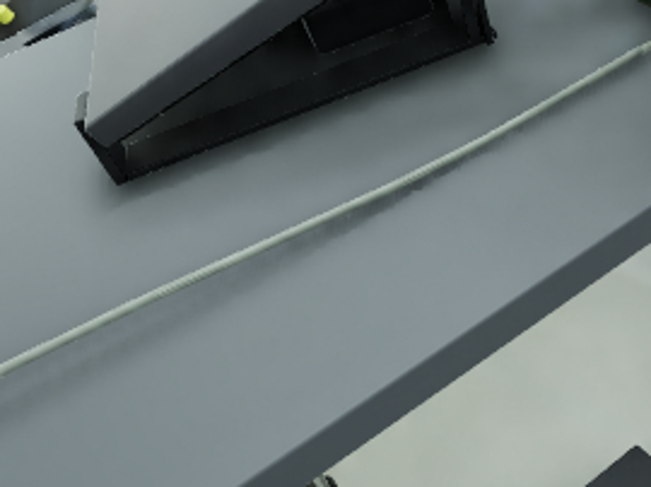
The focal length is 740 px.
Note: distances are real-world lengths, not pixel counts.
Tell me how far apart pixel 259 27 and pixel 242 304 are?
17.2 cm

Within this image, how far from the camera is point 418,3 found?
54.8 cm

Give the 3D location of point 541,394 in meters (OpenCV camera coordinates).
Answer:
(0.362, 0.253, 1.215)

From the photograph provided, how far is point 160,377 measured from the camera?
372mm

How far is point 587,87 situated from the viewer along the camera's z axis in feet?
1.387

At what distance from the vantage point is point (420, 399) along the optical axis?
0.331 metres

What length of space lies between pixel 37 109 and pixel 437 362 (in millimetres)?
459

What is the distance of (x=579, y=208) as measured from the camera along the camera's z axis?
35.1 centimetres

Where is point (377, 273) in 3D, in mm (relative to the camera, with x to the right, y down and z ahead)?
(27, 14, 370)

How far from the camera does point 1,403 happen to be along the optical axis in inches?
15.72

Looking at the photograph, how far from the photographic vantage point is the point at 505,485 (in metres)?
1.127

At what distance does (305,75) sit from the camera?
0.552m

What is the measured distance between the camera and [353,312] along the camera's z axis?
0.357 m

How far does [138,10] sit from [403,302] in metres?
0.335

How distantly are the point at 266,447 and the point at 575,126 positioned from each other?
0.768 ft

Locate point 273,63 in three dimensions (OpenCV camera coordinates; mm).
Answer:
(-36, -138, 584)
